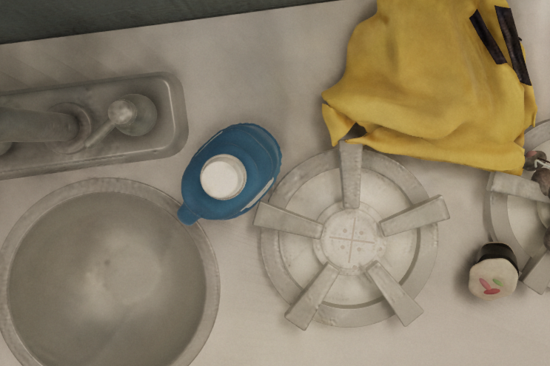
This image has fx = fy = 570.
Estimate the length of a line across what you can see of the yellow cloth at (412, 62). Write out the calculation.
Physical span ≈ 13.5 cm
Opposite edges: (347, 52), (531, 82)
Span in the image = √((531 − 347)² + (82 − 52)²) = 186 px
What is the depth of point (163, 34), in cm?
41.1
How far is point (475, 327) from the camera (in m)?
0.42
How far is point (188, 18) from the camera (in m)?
0.41
